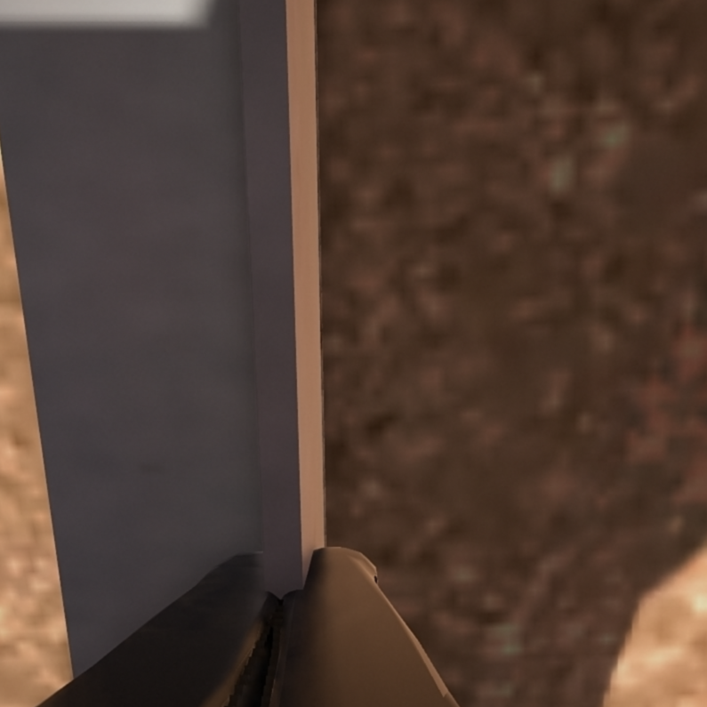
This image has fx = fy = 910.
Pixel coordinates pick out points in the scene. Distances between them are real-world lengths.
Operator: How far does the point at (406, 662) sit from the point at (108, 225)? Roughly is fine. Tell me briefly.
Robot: Looks like 4 centimetres.
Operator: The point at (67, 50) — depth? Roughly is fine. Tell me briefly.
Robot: Depth: 7 centimetres.
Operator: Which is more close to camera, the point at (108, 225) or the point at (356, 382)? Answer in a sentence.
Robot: Pretty sure it's the point at (108, 225).
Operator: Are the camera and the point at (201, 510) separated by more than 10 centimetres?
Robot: no
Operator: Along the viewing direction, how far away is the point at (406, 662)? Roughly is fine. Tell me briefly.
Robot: About 4 centimetres from the camera.
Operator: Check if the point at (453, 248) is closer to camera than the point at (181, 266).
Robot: no
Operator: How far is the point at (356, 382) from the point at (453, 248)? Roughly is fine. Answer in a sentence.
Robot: My estimate is 2 centimetres.
